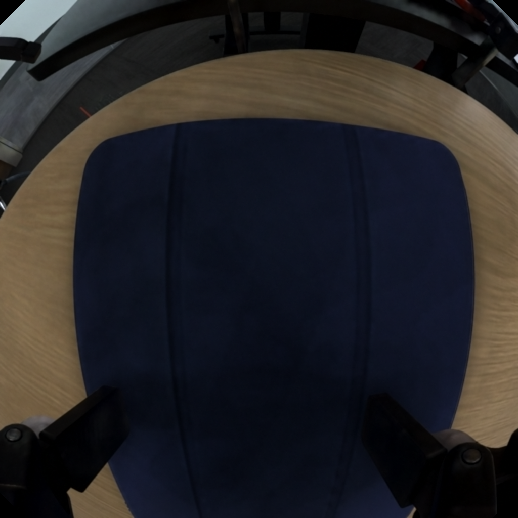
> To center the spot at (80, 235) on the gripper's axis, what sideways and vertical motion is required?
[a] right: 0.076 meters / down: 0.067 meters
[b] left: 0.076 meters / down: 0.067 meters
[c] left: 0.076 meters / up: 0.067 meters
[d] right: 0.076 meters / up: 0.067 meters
[c] left: 0.076 meters / up: 0.067 meters
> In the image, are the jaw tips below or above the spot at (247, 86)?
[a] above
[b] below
[b] below
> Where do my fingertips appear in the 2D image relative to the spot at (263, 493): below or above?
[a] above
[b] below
[a] above
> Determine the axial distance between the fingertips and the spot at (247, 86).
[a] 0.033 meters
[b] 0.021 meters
[b] 0.021 meters
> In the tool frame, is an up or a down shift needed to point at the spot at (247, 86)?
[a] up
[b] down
[a] up
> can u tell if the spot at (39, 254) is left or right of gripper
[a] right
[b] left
[b] left
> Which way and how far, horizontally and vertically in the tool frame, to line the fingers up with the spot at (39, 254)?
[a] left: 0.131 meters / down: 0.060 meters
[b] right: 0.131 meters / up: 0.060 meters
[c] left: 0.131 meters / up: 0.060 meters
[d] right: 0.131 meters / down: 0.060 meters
[c] left: 0.131 meters / up: 0.060 meters
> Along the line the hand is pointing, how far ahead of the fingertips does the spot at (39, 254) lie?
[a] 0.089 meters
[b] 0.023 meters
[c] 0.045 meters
[b] 0.023 meters
